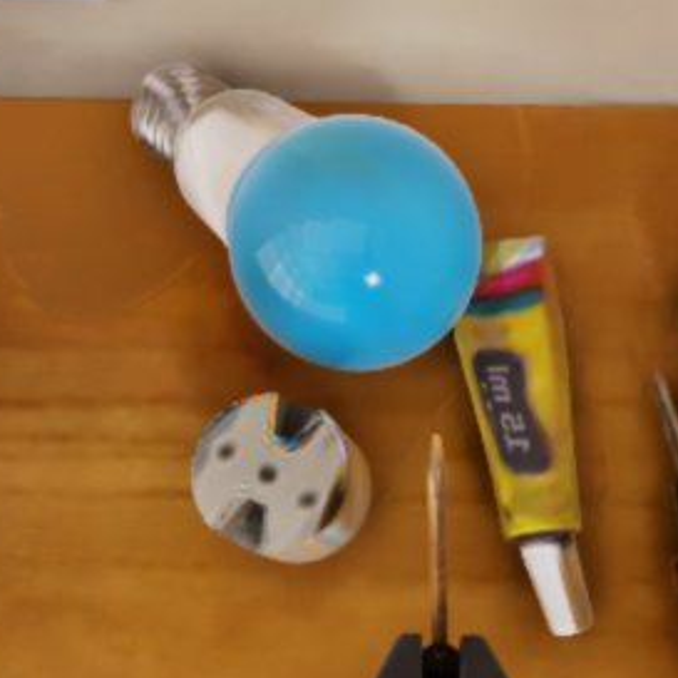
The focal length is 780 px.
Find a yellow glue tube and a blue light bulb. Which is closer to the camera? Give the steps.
Yellow glue tube: pixel (542, 497), depth ≈ 18.2 cm
Blue light bulb: pixel (311, 257), depth ≈ 15.6 cm
Depths: 15.6 < 18.2
Closer to the camera: blue light bulb
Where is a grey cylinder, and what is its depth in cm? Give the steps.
Pixel: (281, 480)
Opposite edges: (256, 553), (307, 406)
Size in pixels = √((307 − 256)² + (553 − 406)²) = 156 px
Actual size ≈ 3.3 cm
Depth = focal length × actual size ÷ size in pixels = 780 × 3.3 ÷ 156 = 16.5 cm
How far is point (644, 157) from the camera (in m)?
0.22
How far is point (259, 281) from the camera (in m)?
0.16
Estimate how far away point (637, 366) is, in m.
0.21
